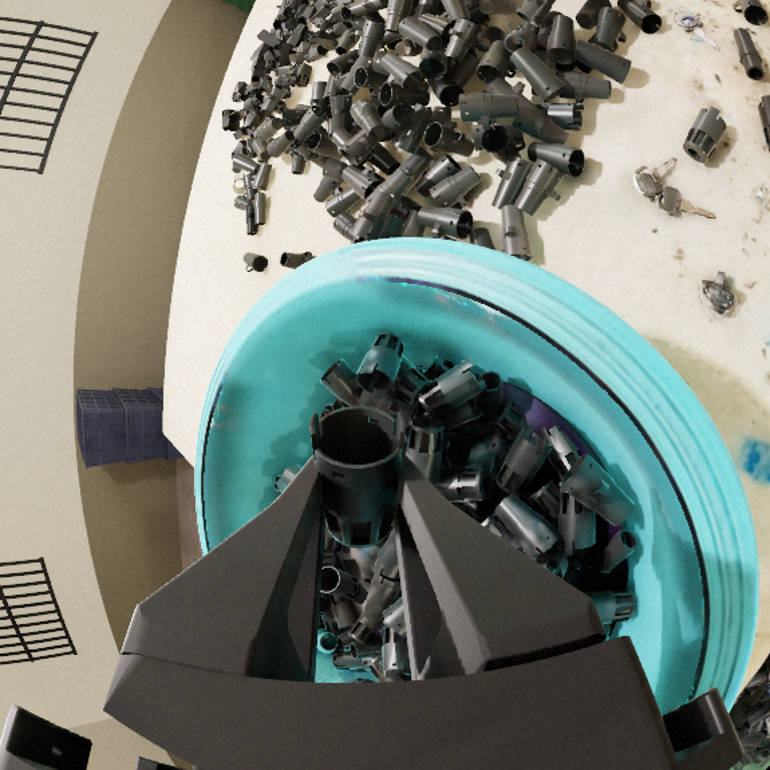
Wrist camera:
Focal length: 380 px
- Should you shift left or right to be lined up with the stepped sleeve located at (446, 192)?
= right
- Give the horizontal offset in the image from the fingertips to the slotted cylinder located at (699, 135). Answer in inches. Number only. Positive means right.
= 10
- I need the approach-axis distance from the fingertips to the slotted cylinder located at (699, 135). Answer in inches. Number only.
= 5
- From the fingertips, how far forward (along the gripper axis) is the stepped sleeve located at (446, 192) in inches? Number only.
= 10
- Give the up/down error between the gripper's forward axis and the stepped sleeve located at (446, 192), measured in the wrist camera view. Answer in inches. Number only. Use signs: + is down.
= -3
